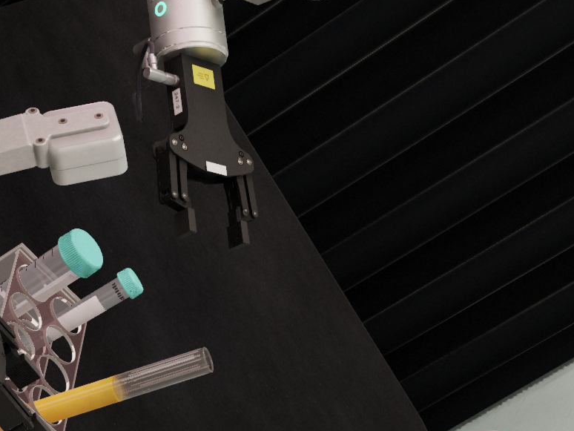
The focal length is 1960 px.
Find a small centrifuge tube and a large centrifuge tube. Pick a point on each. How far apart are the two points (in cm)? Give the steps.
Small centrifuge tube: pixel (118, 294), depth ≈ 142.8 cm
Large centrifuge tube: pixel (47, 268), depth ≈ 139.1 cm
Gap in the image plane ≈ 4.9 cm
Depth gap = 142.8 - 139.1 = 3.7 cm
Straight-line distance = √(gap in the image plane² + depth gap²) = √(4.9² + 3.7²) = 6.1 cm
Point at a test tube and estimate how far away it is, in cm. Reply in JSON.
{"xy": [58, 409], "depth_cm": 134.3}
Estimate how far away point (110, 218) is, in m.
1.72
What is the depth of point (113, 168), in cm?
108.3
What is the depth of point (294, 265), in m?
2.01
